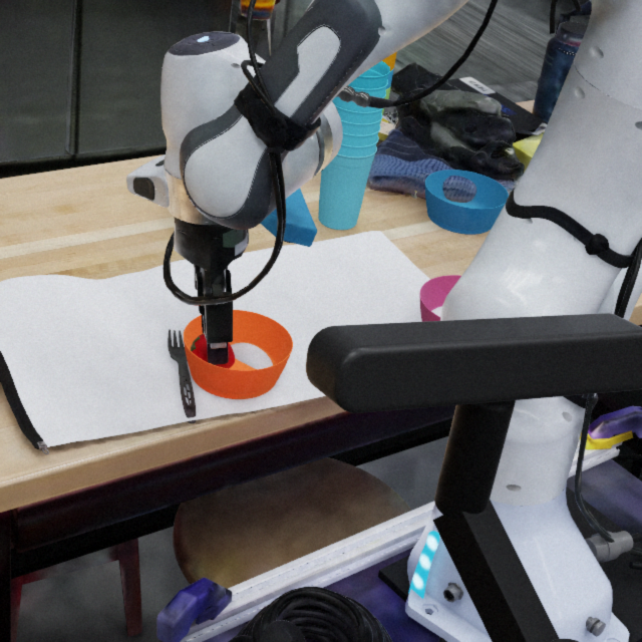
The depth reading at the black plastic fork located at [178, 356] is 139 cm.
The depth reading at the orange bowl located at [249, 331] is 141 cm.
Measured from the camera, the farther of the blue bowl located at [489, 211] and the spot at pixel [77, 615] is the spot at pixel [77, 615].
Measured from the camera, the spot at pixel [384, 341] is 53 cm away.
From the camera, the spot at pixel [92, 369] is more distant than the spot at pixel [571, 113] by 42 cm.
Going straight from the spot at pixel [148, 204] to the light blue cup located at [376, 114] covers 33 cm.
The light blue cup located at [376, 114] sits 162 cm from the camera.
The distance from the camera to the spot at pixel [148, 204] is 170 cm.
